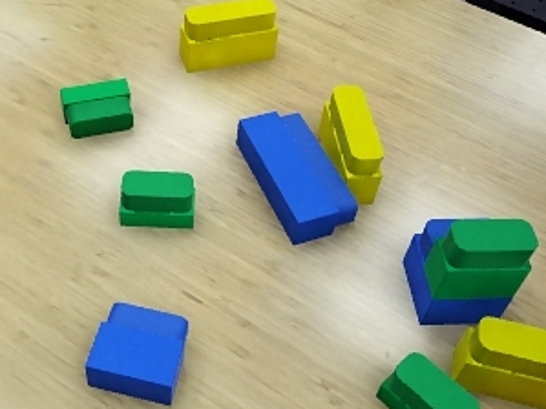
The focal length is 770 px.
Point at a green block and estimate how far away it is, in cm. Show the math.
Position in the image: (136, 209)
Edge pixels: (120, 197), (195, 201)
Size in the image = sqrt((195 - 120)**2 + (201 - 197)**2) = 75 px
True size ~ 6.2 cm
Distance = focal length * true size / size in the image = 770 * 6.2 / 75 = 63.7 cm
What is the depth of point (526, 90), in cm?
79.1
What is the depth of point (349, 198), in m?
0.65
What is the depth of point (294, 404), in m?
0.56
